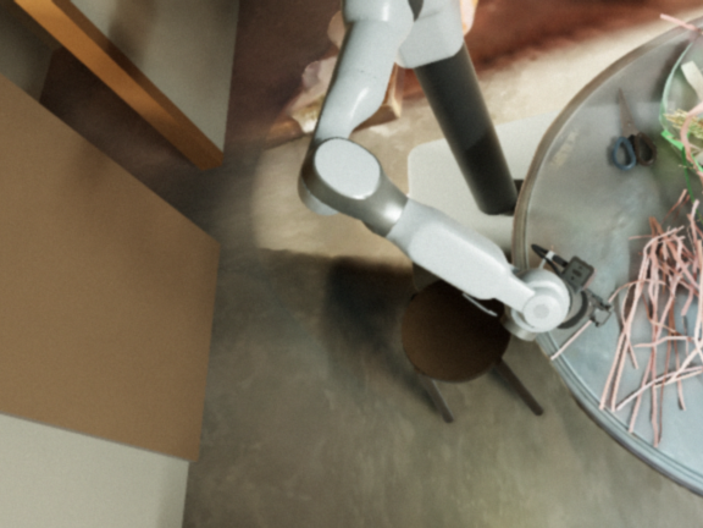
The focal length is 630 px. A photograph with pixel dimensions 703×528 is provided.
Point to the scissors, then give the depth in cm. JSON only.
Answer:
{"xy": [627, 127], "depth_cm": 132.5}

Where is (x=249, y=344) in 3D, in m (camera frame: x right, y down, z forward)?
(-0.399, 0.312, 2.470)

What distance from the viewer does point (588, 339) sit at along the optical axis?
1190 mm

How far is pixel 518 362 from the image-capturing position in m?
2.031

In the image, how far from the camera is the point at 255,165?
286.0cm

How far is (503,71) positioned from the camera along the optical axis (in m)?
2.529

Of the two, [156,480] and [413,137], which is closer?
[156,480]

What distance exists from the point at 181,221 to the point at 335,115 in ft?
5.570

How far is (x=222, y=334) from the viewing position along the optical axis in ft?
8.337

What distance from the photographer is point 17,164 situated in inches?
71.30

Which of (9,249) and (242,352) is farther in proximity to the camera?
(242,352)

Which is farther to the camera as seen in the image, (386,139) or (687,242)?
(386,139)

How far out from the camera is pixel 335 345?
2.318m

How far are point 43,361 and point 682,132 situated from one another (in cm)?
167.7

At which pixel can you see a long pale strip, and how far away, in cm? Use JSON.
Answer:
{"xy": [688, 69], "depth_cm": 131.2}

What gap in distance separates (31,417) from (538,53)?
2179 mm

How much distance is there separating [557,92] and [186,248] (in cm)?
154.8

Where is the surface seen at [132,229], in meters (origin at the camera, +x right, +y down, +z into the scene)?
(-0.774, -0.123, 2.227)

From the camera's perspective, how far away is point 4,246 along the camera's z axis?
172.2 cm
